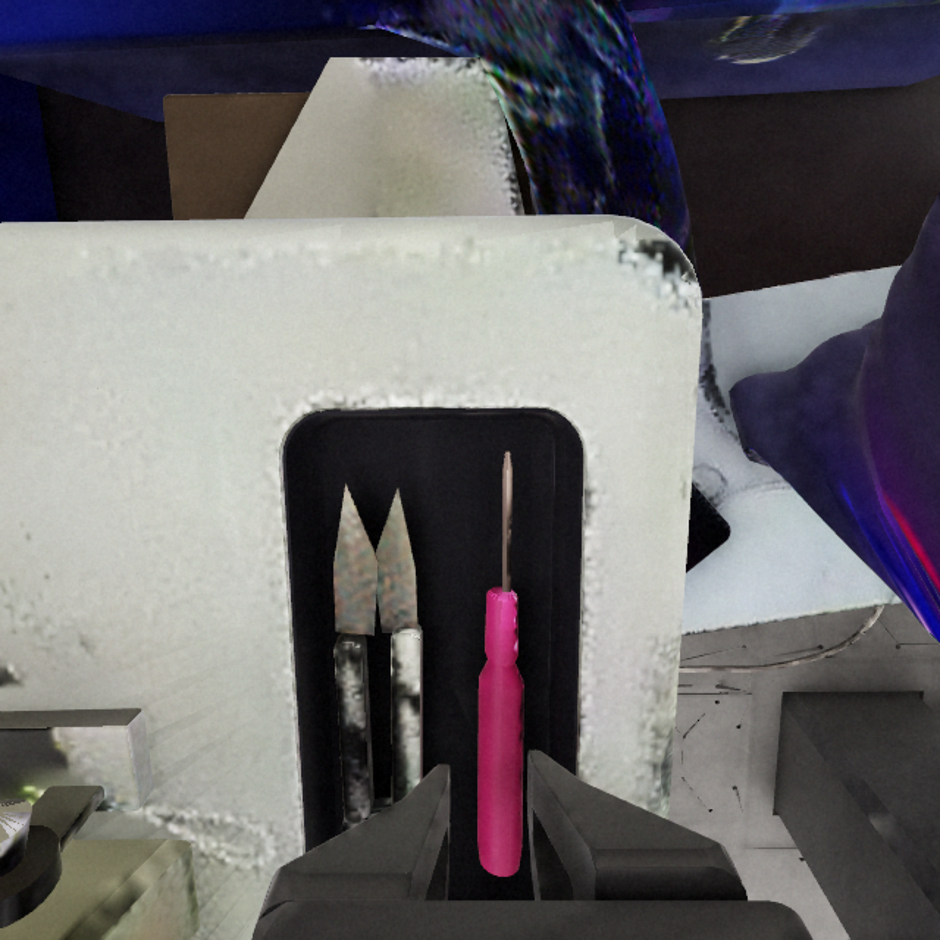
Getting the TCP in line with the brown cardboard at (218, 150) takes 5.3 in to the left and 7.3 in up.
To aim the arm at the thread snips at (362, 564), jog it 1.2 in to the left and 1.8 in up.
The gripper is lined up with the surface at (388, 466) once it moves 1.0 in to the left and 2.7 in up.
Measured sideways from the fingers, the position of the surface at (544, 589) is 0.6 in to the right.
The gripper, to aim squarely at the surface at (544, 589), must move in the image up.
